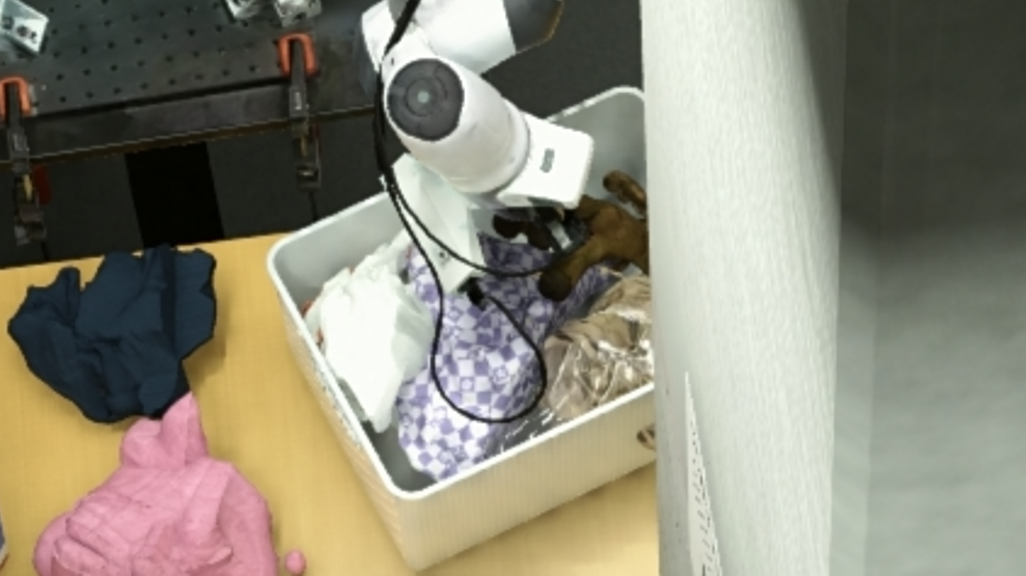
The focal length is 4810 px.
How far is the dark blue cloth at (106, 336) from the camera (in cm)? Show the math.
Real size ≈ 18.1 cm
Edge pixels: (17, 345), (213, 326)
Size in the image = √((213 - 17)² + (345 - 326)²) = 197 px
Distance = focal length × real size / size in the image = 4810 × 18.1 / 197 = 441.9 cm
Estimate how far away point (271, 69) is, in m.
4.478
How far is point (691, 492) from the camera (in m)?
3.477
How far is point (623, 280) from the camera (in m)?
4.350
